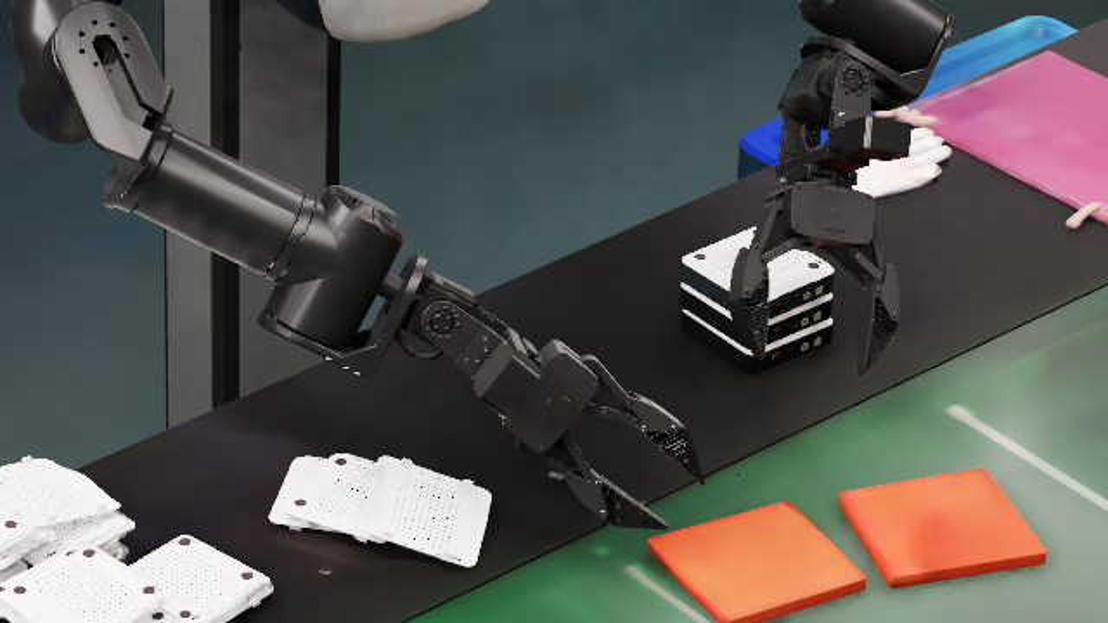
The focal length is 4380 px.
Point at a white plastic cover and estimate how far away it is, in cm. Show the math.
Position in the image: (464, 526)
Opposite edges: (369, 491), (484, 529)
Apparent size = √((484 − 369)² + (529 − 491)²) = 121 px
Physical size ≈ 10.2 cm
Depth = focal length × physical size ÷ apparent size = 4380 × 10.2 ÷ 121 = 369.2 cm
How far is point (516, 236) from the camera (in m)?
5.540
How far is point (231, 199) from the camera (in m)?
3.481
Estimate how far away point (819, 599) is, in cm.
360.8
